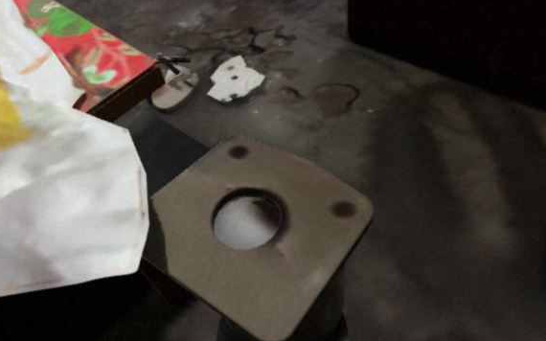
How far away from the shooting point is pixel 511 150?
2.218ft

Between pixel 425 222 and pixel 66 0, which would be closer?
pixel 425 222

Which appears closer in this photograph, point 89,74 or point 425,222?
point 89,74

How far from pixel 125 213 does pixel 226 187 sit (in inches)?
3.06

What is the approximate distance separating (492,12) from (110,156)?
24.31 inches

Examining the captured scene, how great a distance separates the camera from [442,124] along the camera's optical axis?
72.4 cm

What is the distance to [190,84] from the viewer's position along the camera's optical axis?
0.834 m

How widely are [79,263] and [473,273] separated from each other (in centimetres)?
50.5

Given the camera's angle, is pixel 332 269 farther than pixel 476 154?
No

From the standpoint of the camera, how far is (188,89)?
32.53 inches

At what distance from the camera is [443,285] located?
0.563 m

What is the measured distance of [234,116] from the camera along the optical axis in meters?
0.792

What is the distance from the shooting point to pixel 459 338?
0.523 metres

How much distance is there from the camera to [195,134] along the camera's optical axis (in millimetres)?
776

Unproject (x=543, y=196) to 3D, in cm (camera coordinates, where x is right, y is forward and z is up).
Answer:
(36.6, 62.3, -3.6)

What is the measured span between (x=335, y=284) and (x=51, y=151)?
191 mm

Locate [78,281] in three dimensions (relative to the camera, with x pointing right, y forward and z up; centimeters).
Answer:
(-8.5, 19.7, -4.8)

